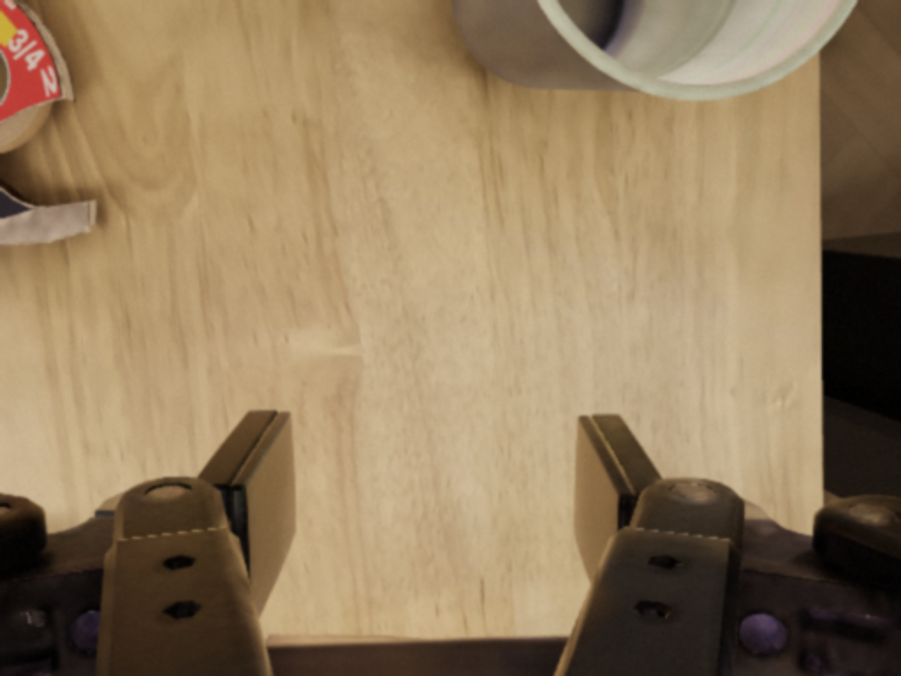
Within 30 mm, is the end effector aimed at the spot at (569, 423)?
no

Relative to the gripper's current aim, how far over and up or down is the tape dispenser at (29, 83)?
130 mm left and 71 mm up

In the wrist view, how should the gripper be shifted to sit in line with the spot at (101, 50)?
114 mm left and 83 mm up

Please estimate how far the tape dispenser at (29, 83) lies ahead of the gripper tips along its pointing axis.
158 mm

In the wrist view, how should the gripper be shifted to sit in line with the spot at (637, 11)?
67 mm right and 97 mm up

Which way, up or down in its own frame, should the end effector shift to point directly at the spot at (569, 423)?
down

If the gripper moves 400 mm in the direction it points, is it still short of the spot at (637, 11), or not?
no

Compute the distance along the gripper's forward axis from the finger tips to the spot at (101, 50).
181 mm

